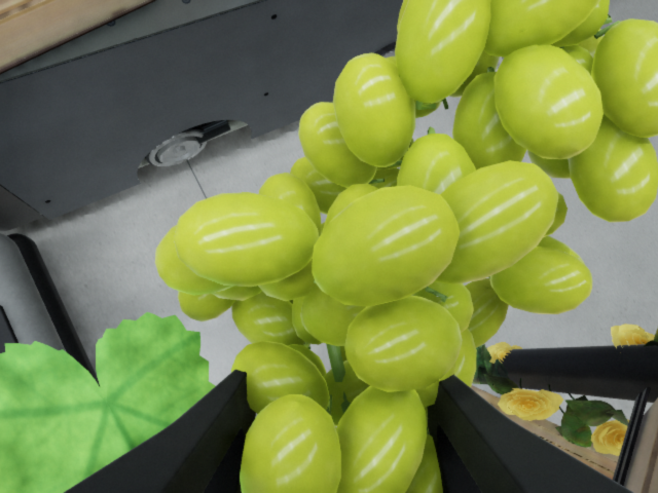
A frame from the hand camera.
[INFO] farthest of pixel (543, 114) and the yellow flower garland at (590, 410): the yellow flower garland at (590, 410)
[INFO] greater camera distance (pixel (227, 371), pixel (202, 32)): pixel (227, 371)
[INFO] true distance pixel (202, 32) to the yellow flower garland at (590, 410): 623 mm
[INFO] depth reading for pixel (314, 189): 142 mm
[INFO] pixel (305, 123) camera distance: 114 mm
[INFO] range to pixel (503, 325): 1101 mm
